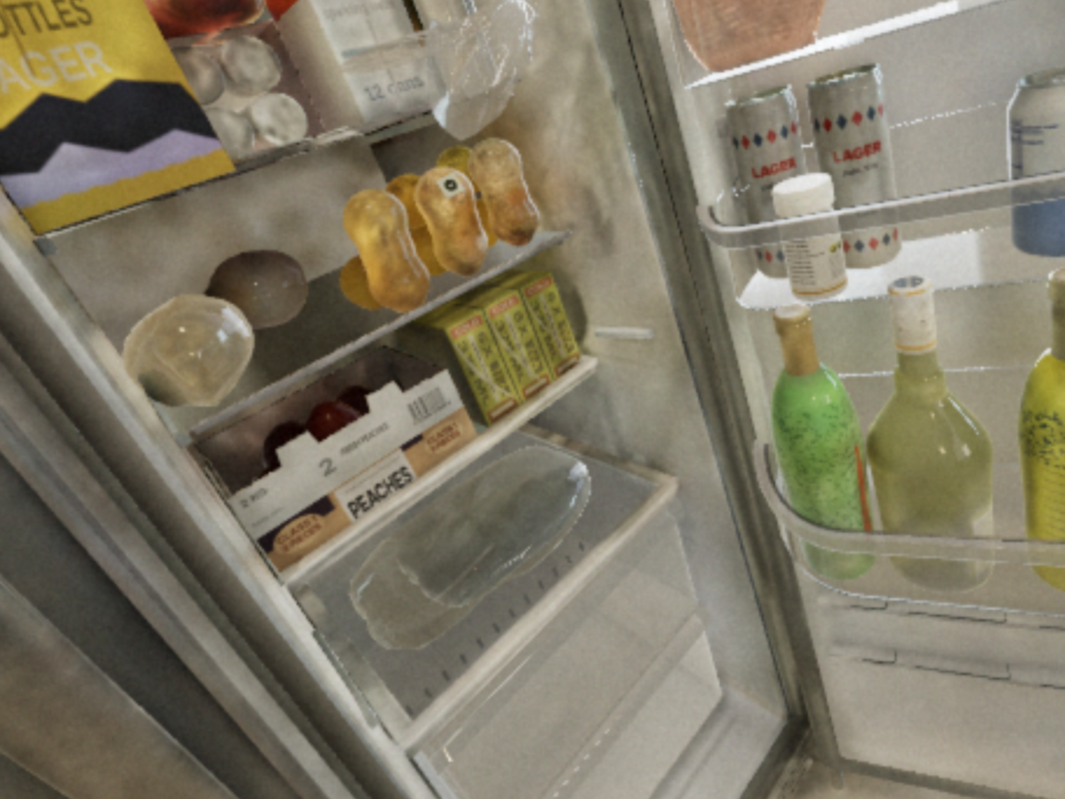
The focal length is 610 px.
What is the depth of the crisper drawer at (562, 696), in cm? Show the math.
Real span ≈ 37.2 cm
Opposite edges: (461, 798), (688, 571)
Span in the image = √((688 - 461)² + (798 - 571)²) = 321 px
Distance from the camera = focal length · real span / span in the image = 610 · 37.2 / 321 = 70.7 cm
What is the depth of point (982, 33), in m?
0.46
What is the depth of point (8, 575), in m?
0.25
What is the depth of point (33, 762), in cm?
22.9
